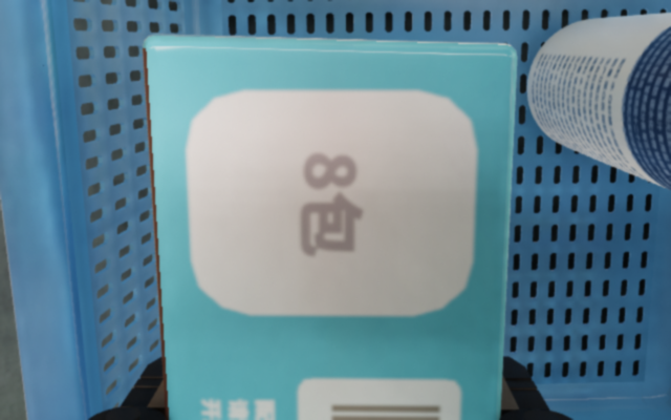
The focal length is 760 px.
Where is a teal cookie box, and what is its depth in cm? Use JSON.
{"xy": [303, 267], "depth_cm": 10.9}
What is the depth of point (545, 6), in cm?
29.0
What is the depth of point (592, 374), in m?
0.323
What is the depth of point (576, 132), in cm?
24.5
